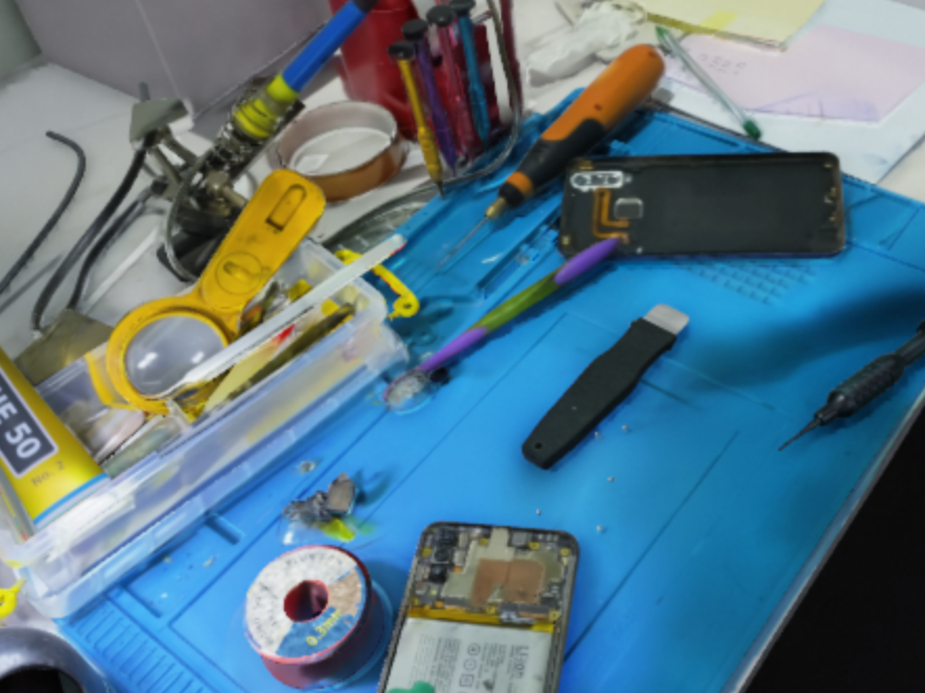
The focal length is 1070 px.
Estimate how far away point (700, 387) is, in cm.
54.4
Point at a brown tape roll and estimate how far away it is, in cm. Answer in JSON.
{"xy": [341, 111], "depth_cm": 73.6}
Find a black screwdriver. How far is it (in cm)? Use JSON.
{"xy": [888, 372], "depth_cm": 51.7}
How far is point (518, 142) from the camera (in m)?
0.693
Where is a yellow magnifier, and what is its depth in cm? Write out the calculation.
Position in the image: (168, 335)
Edges: (120, 394), (309, 179)
Span in the image = sqrt((309 - 120)^2 + (394 - 179)^2) = 286 px
Physical span ≈ 14.9 cm
Distance = focal length * physical span / span in the image = 1070 * 14.9 / 286 = 55.7 cm
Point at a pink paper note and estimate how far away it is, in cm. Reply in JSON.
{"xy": [882, 69], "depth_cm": 71.0}
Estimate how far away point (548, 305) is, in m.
0.598
